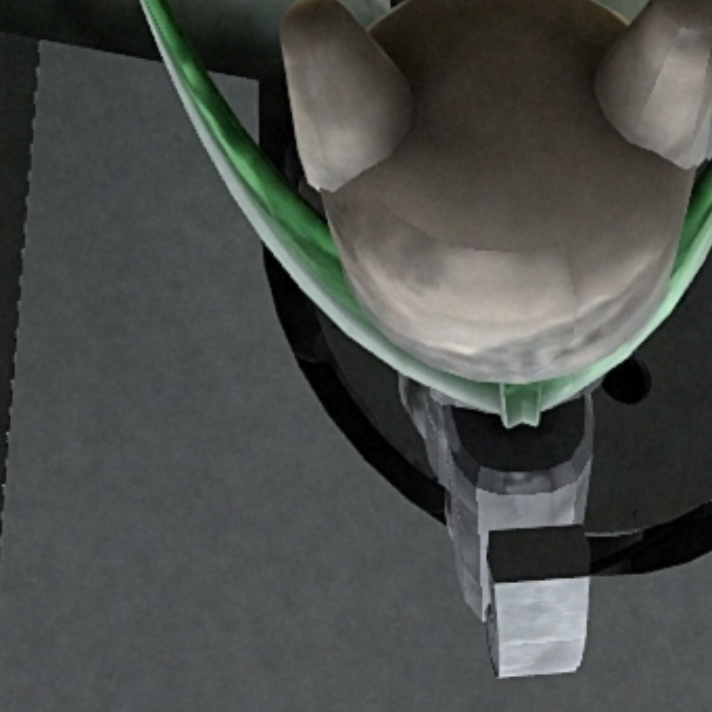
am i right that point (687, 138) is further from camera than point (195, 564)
No
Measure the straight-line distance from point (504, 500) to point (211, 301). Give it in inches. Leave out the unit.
9.8
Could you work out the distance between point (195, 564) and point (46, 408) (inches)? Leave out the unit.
2.2
